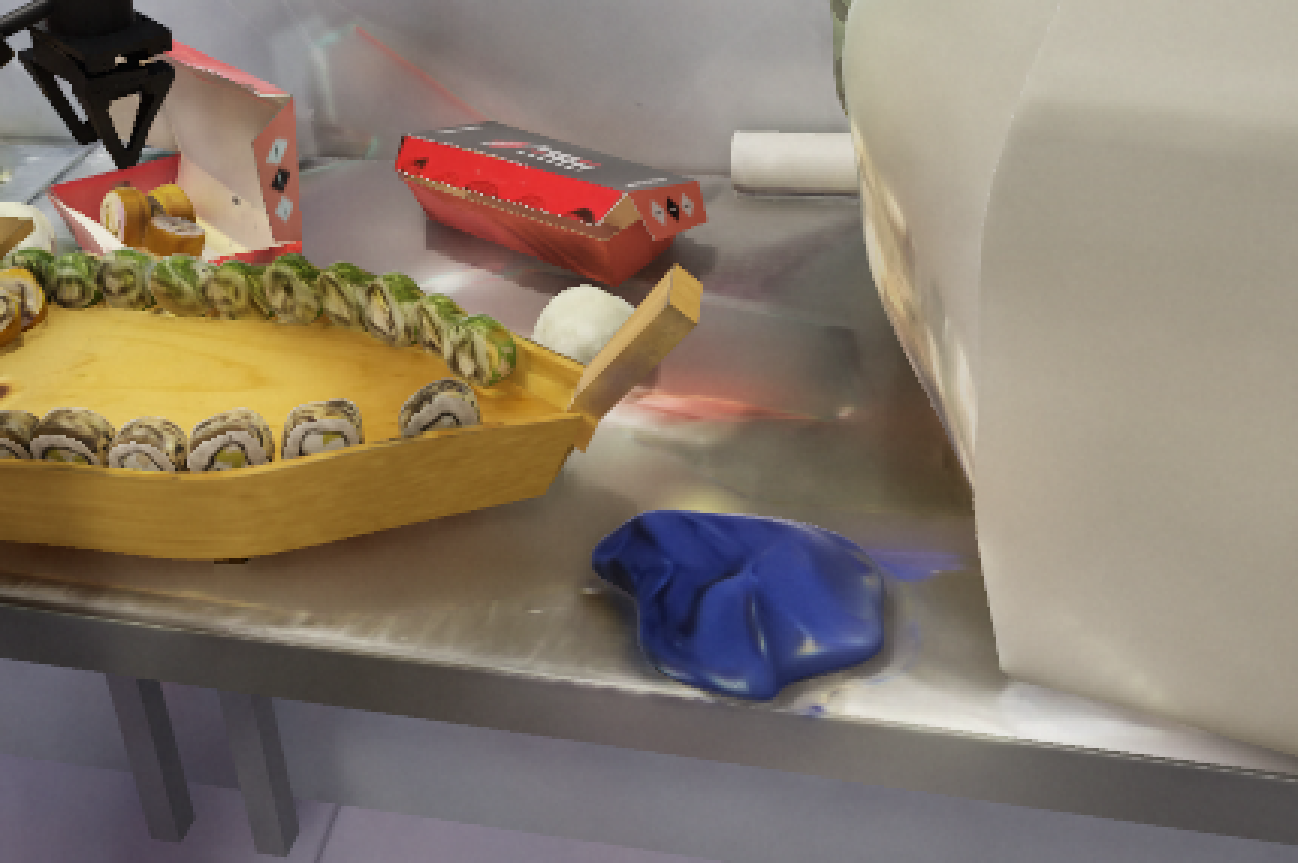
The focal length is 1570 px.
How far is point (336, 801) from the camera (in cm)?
177.8
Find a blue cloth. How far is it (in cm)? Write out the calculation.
Location: (744, 598)
Opposite edges: (628, 599), (884, 617)
Apparent span = √((884 - 628)² + (617 - 599)²) = 257 px
True span ≈ 13.1 cm
Distance from the camera = focal length · true span / apparent span = 1570 · 13.1 / 257 = 80.0 cm
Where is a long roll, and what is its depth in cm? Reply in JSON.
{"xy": [777, 164], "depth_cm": 121.3}
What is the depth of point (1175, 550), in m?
0.68
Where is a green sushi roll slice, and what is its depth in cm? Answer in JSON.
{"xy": [472, 363], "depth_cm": 89.7}
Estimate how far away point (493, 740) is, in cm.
167.2
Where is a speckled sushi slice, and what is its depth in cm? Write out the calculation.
Location: (242, 445)
Opposite edges: (190, 439), (273, 439)
Apparent span = 273 - 190 = 83 px
True span ≈ 4.2 cm
Distance from the camera = focal length · true span / apparent span = 1570 · 4.2 / 83 = 79.4 cm
